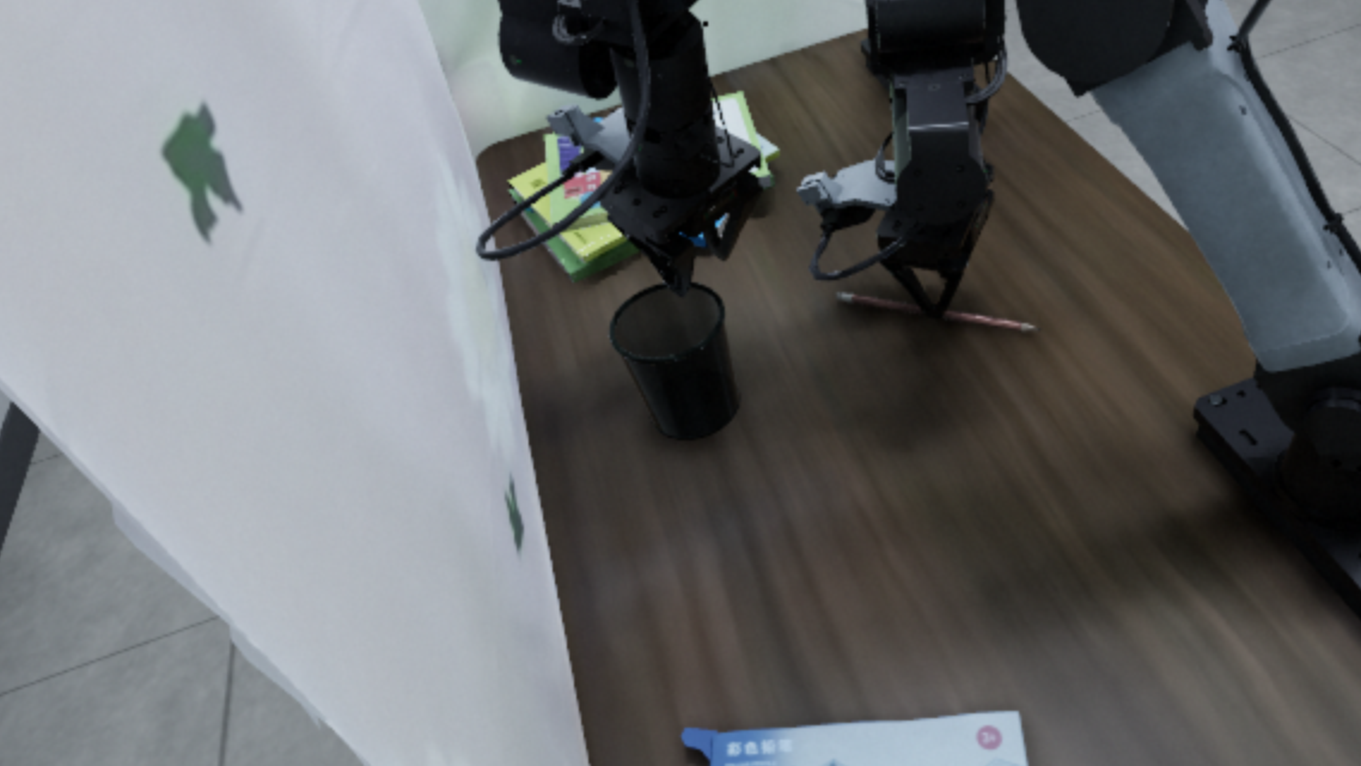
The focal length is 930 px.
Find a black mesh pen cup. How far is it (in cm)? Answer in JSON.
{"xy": [673, 348], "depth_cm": 77.1}
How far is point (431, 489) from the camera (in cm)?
37.5
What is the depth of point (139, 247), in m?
0.217
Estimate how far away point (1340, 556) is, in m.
0.562
